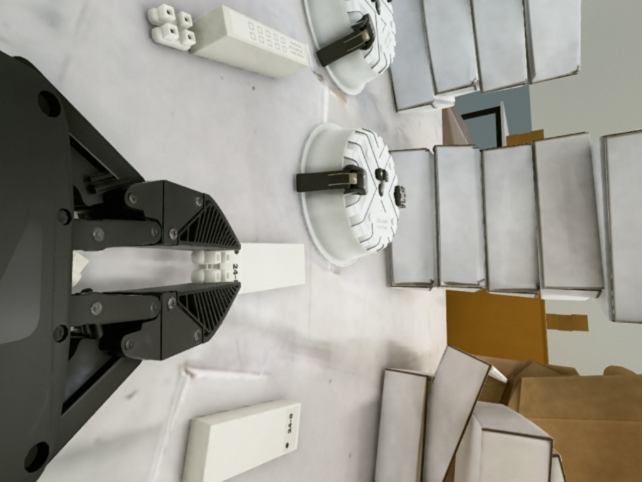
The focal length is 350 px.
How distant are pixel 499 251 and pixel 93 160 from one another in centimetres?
48.2

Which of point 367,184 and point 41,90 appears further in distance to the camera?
point 367,184

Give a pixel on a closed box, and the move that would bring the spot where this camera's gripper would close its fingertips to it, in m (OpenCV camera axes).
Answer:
[573, 245], offset (0.369, -0.009, 0.226)

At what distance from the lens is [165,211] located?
130 mm

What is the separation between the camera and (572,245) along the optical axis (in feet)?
1.40

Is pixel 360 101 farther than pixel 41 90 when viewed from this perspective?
Yes

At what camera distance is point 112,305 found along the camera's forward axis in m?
0.10

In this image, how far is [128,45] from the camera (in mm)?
197

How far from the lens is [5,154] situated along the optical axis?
61mm

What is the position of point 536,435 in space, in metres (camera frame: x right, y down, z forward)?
(0.204, 0.183, 0.328)

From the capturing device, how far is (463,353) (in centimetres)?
43.6

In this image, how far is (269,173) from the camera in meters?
0.30

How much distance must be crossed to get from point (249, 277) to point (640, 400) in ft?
1.68

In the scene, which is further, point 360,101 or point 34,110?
point 360,101

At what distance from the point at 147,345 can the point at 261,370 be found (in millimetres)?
171

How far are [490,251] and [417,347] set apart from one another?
23.5cm

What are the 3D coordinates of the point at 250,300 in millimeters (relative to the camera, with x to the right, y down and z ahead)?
(-55, 46, 269)

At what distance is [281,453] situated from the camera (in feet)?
0.86

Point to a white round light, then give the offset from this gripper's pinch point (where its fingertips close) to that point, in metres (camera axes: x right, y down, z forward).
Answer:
[358, 206], offset (0.094, -0.047, 0.126)
